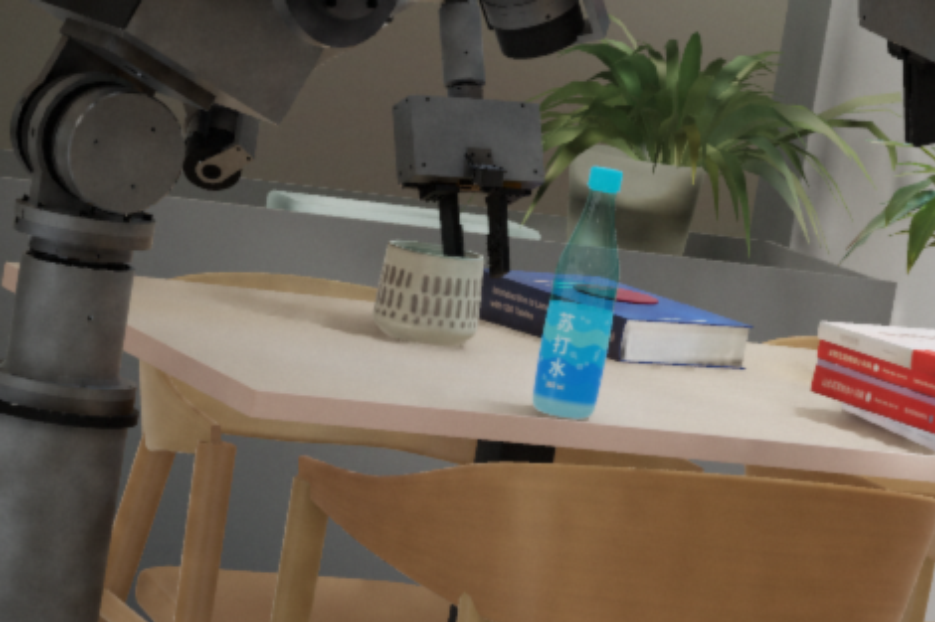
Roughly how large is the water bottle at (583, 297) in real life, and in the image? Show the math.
Actual size ≈ 20.7 cm
Edges: (560, 416), (605, 192)
Size in pixels = √((605 − 560)² + (416 − 192)²) = 228 px
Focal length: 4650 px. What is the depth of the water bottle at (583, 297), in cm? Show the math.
Distance from the camera = focal length × actual size ÷ size in pixels = 4650 × 20.7 ÷ 228 = 422.2 cm
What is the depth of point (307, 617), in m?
4.378
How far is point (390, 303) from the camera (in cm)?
456.3
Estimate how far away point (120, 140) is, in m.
4.029
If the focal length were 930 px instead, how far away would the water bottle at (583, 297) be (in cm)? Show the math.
Distance from the camera = focal length × actual size ÷ size in pixels = 930 × 20.7 ÷ 228 = 84.4 cm
